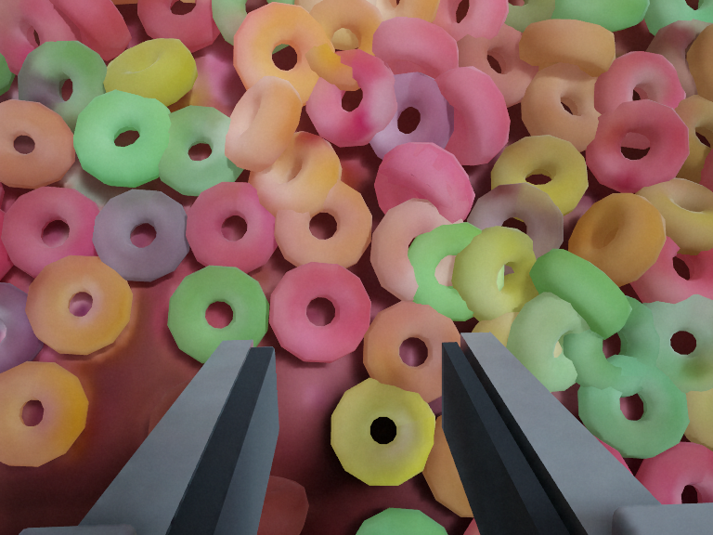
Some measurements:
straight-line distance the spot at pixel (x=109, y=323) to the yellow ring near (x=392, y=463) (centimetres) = 5.4
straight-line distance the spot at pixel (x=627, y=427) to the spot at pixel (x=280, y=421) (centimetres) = 5.9
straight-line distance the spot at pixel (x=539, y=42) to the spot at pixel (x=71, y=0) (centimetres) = 8.6
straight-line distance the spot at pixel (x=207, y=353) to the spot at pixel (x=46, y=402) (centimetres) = 2.8
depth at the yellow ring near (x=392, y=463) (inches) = 3.8
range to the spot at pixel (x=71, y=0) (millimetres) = 112
